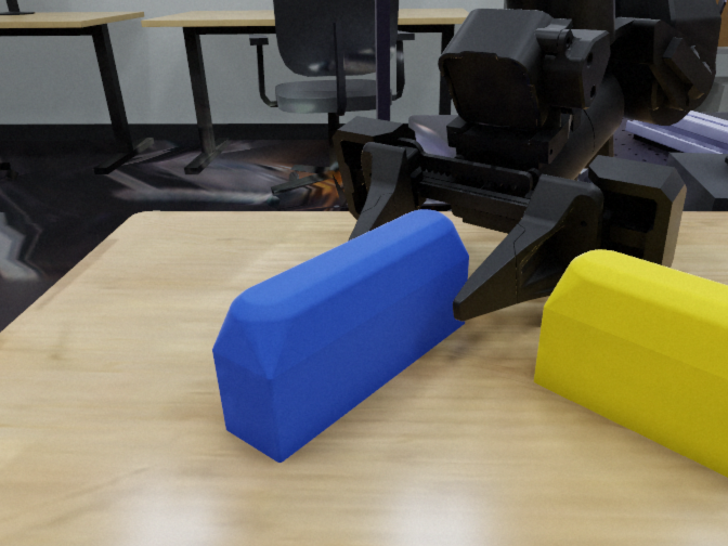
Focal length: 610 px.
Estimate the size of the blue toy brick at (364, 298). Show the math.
Actual span ≈ 12.8 cm
Edge pixels: (222, 407), (456, 229)
Apparent span = √((456 - 222)² + (407 - 229)²) = 294 px
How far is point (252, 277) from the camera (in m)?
0.359
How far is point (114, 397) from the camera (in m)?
0.259
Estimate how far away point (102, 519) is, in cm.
20.1
